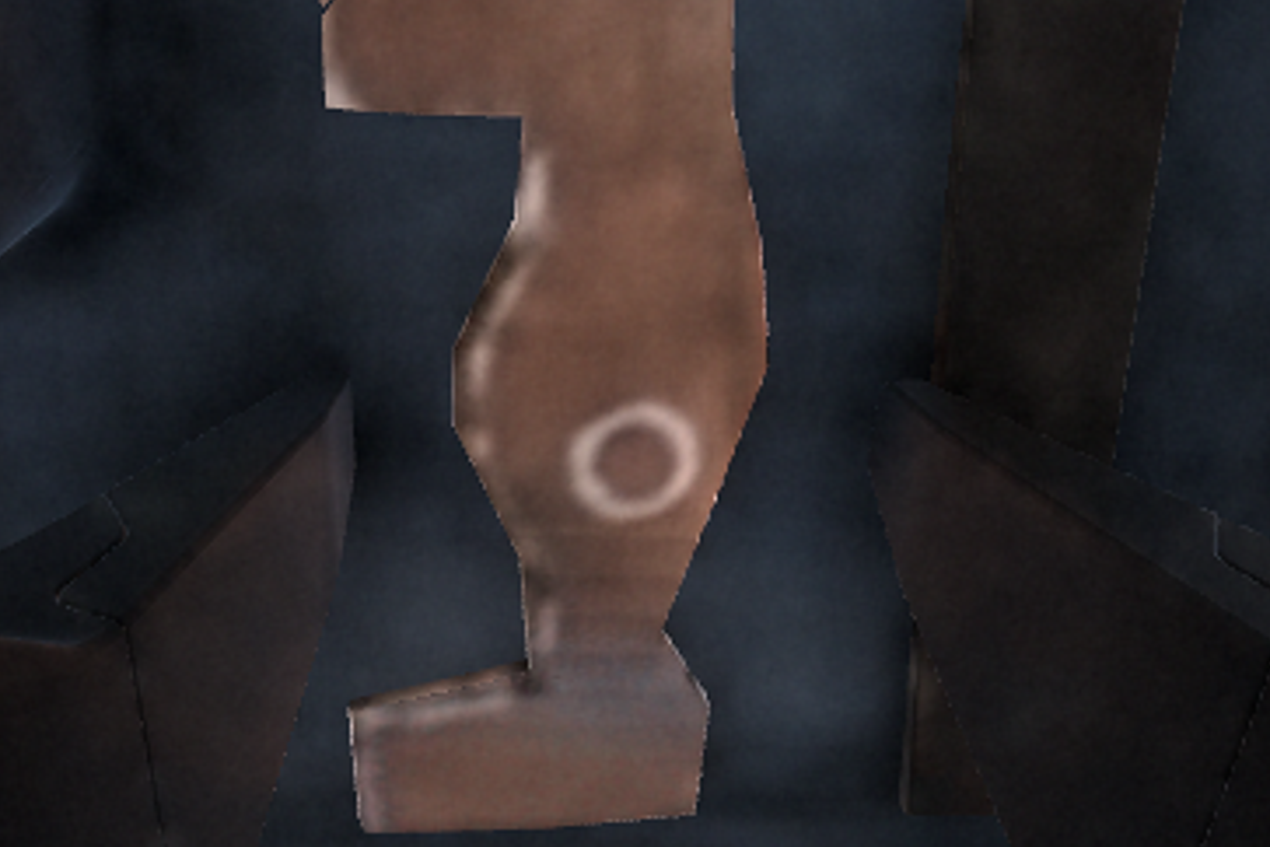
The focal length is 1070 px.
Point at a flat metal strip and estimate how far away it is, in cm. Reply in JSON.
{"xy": [1072, 243], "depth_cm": 10.4}
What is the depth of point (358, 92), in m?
0.097
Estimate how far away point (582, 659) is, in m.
0.120
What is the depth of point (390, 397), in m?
0.109
